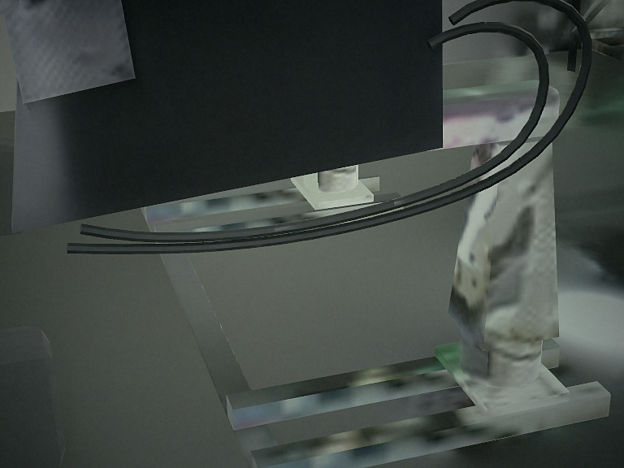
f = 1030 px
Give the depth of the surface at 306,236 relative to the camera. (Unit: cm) The depth is 57.8 cm.
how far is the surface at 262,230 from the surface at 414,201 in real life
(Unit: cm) About 9.1 cm apart.
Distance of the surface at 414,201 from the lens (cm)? Maybe 59.0 cm.
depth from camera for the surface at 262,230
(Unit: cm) That's 56.9 cm.
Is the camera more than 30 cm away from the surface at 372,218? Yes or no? Yes
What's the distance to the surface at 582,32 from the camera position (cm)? Somewhere near 58.1 cm.
